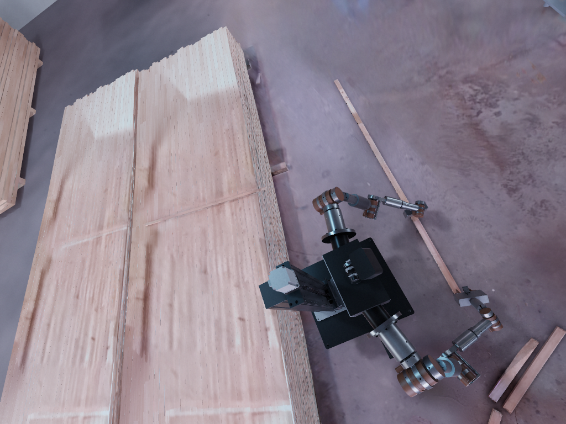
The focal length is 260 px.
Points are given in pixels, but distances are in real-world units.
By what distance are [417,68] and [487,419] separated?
2.611 meters

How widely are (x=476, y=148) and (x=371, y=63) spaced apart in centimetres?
128.5

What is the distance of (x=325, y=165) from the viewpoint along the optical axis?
231.1 cm

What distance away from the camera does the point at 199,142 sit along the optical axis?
2361 millimetres

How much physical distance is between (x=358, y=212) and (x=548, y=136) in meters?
1.374

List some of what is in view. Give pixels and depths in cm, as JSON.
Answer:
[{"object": "long wood strip", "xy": [356, 115], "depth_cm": 236.6}, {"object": "wooden board", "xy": [226, 200], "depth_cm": 201.2}]

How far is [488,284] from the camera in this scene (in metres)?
1.619

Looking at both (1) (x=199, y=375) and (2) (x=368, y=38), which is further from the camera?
(2) (x=368, y=38)

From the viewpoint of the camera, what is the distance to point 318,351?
1811 mm

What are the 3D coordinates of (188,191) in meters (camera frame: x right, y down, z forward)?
(-0.801, -0.176, 2.201)

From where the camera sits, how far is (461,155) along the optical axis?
194.7cm

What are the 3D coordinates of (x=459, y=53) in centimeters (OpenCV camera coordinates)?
(153.4, -138.1, 225.1)

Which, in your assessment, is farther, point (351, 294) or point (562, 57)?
point (562, 57)

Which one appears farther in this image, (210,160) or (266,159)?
(266,159)

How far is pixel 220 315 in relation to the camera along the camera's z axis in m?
1.707

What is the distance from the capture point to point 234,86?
8.093ft

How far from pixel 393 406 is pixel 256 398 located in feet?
2.742

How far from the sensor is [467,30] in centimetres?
230.6
